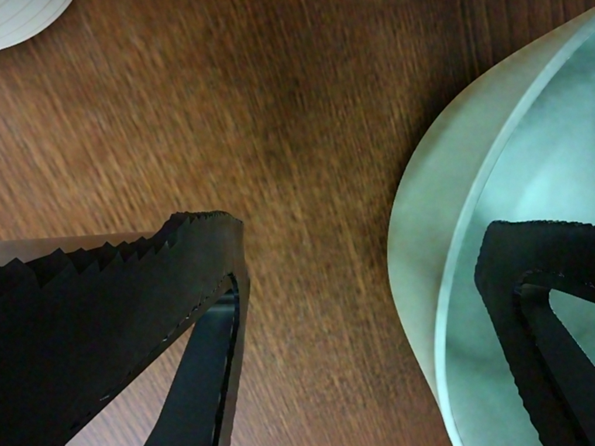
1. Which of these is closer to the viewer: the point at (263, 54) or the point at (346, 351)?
the point at (263, 54)
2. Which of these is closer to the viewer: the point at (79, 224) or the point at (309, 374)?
the point at (79, 224)
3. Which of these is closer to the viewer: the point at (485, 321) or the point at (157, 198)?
the point at (157, 198)
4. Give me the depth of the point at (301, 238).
10.4 cm
